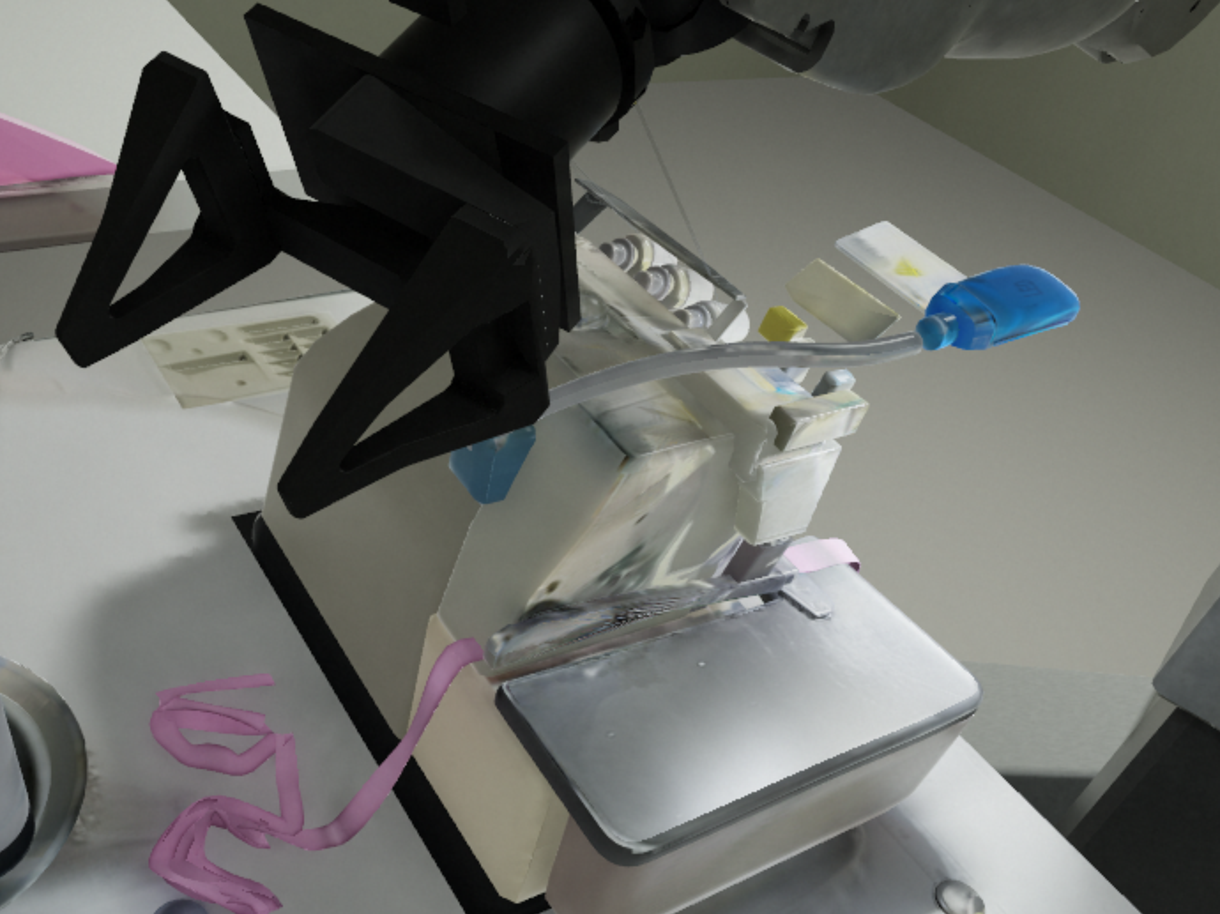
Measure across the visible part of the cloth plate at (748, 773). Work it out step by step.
Physical size ≈ 11.6 cm
Opposite edges: (701, 624), (788, 859)
Size in pixels = √((788 - 701)² + (859 - 624)²) = 251 px
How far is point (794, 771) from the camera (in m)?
0.489
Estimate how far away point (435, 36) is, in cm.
30.4
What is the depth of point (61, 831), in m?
0.416
